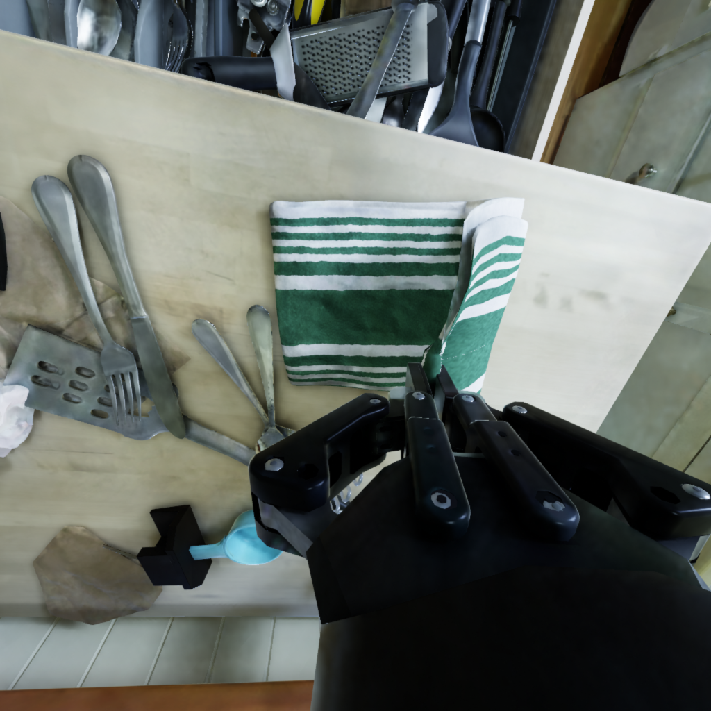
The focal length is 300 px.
finger-to-table knife at <85, 178> gap: 279 mm
Wrist camera up/down from the gripper axis toward the fork at <54, 209>: Up
the open drawer at <560, 32> z-depth: 307 mm
the fork at <54, 209> camera range: 224 mm
TCP vertical move in camera frame for the open drawer at <560, 32>: Up
